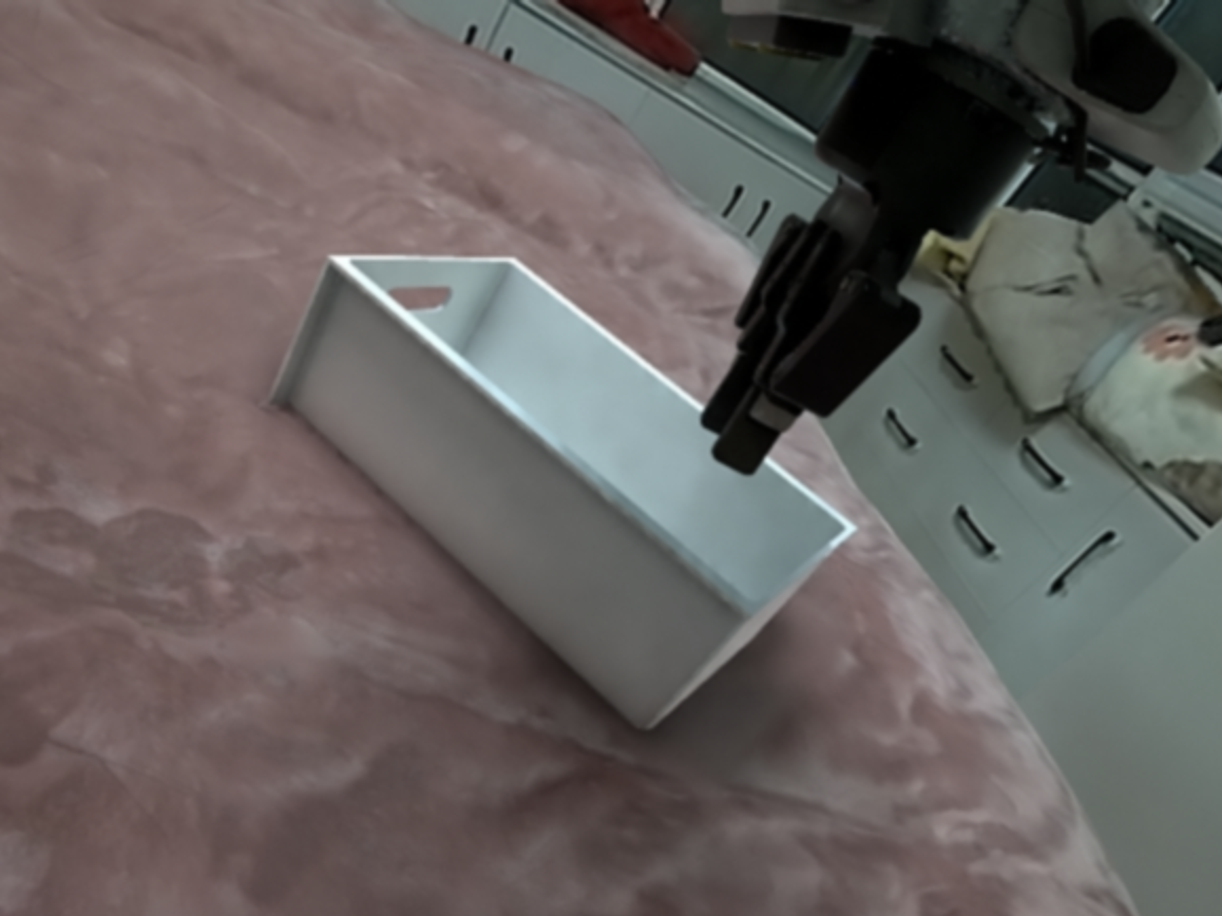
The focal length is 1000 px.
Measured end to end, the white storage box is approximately 29.4 cm.
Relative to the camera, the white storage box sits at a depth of 48.0 cm.
